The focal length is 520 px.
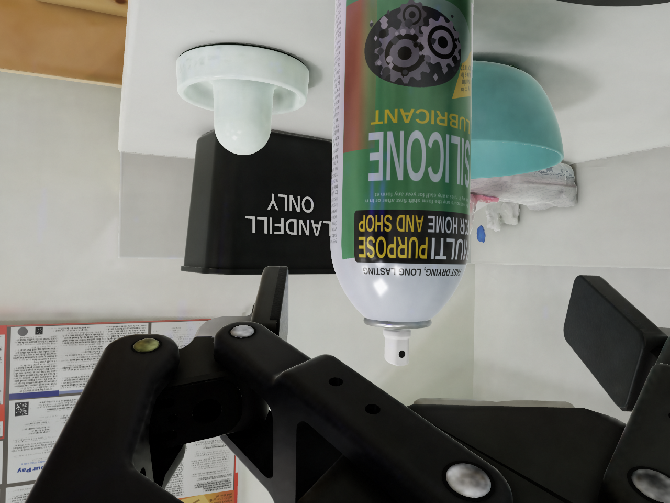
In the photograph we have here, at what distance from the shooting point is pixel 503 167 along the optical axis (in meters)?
0.48

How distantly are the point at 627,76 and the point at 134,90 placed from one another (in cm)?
41.3

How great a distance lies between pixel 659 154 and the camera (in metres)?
0.66

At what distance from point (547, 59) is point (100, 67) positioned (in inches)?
21.77

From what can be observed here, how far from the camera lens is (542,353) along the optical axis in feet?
2.78

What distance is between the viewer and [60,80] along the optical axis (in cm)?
72.7

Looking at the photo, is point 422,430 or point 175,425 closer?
point 422,430

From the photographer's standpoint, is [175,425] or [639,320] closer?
[175,425]

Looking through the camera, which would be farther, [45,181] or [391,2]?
[45,181]

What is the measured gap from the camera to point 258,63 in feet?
1.19

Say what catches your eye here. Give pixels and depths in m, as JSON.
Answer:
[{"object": "spray can", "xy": [404, 170], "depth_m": 0.220}, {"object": "citrus juicer", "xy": [215, 75], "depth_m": 0.360}]

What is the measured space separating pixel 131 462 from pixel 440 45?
0.20m

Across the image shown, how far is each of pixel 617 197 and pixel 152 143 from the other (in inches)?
24.67

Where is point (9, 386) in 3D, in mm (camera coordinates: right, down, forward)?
(-431, 178, 694)

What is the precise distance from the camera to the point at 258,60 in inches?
14.22

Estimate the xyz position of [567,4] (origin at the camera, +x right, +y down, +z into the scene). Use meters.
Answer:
(0.131, -0.140, 0.297)

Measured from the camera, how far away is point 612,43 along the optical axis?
0.35 meters

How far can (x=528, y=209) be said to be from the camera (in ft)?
2.81
